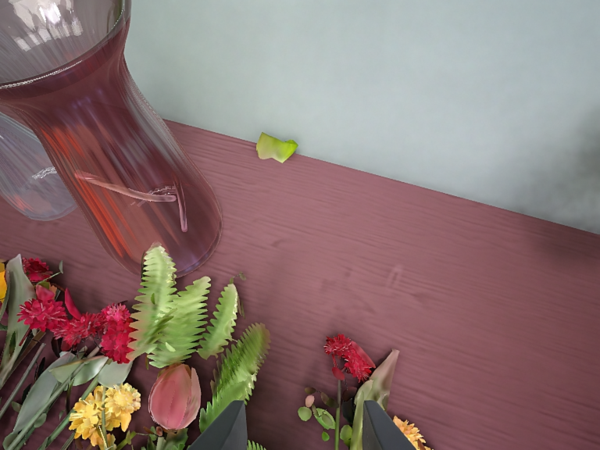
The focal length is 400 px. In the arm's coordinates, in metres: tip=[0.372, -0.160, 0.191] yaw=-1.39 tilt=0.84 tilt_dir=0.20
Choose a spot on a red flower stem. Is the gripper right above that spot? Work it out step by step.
Red flower stem: pixel (44, 311)
Spot straight below the gripper: (313, 442)
Offset right in the image: about -0.187 m
Offset up in the image: about 0.078 m
Image right, in the arm's axes = (cos(yaw), sin(yaw)) = (cos(-1.39), sin(-1.39)) = (0.180, -0.984)
Image up, in the arm's axes = (-sin(yaw), cos(yaw)) = (0.984, 0.180)
Move = offset right * image right + offset up * image up = -0.187 * (0.180, -0.984) + 0.078 * (0.984, 0.180) = (0.043, 0.198) m
New position = tip + move = (0.372, -0.160) + (0.043, 0.198) = (0.415, 0.038) m
Length of the move = sqrt(0.043^2 + 0.198^2) = 0.203 m
Lined up (within 0.02 m)? 0.203 >= 0.02, so no
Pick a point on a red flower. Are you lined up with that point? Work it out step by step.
Red flower: pixel (358, 369)
Spot straight below the gripper: (313, 442)
Offset right in the image: about 0.034 m
Offset up in the image: about 0.047 m
Image right, in the arm's axes = (cos(yaw), sin(yaw)) = (cos(-1.39), sin(-1.39)) = (0.180, -0.984)
Image up, in the arm's axes = (-sin(yaw), cos(yaw)) = (0.984, 0.180)
Move = offset right * image right + offset up * image up = 0.034 * (0.180, -0.984) + 0.047 * (0.984, 0.180) = (0.052, -0.025) m
New position = tip + move = (0.372, -0.160) + (0.052, -0.025) = (0.424, -0.185) m
Length of the move = sqrt(0.052^2 + (-0.025)^2) = 0.058 m
Lined up (within 0.02 m)? 0.058 >= 0.02, so no
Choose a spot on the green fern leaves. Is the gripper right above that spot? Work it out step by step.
Green fern leaves: pixel (169, 325)
Spot straight below the gripper: (313, 442)
Offset right in the image: about -0.108 m
Offset up in the image: about 0.077 m
Image right, in the arm's axes = (cos(yaw), sin(yaw)) = (cos(-1.39), sin(-1.39)) = (0.180, -0.984)
Image up, in the arm's axes = (-sin(yaw), cos(yaw)) = (0.984, 0.180)
Move = offset right * image right + offset up * image up = -0.108 * (0.180, -0.984) + 0.077 * (0.984, 0.180) = (0.056, 0.120) m
New position = tip + move = (0.372, -0.160) + (0.056, 0.120) = (0.428, -0.040) m
Length of the move = sqrt(0.056^2 + 0.120^2) = 0.132 m
Lined up (within 0.02 m)? 0.132 >= 0.02, so no
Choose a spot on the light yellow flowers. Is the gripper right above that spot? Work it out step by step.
Light yellow flowers: pixel (120, 401)
Spot straight below the gripper: (313, 442)
Offset right in the image: about -0.133 m
Offset up in the image: about 0.022 m
Image right, in the arm's axes = (cos(yaw), sin(yaw)) = (cos(-1.39), sin(-1.39)) = (0.180, -0.984)
Image up, in the arm's axes = (-sin(yaw), cos(yaw)) = (0.984, 0.180)
Move = offset right * image right + offset up * image up = -0.133 * (0.180, -0.984) + 0.022 * (0.984, 0.180) = (-0.002, 0.135) m
New position = tip + move = (0.372, -0.160) + (-0.002, 0.135) = (0.370, -0.025) m
Length of the move = sqrt((-0.002)^2 + 0.135^2) = 0.135 m
Lined up (within 0.02 m)? 0.135 >= 0.02, so no
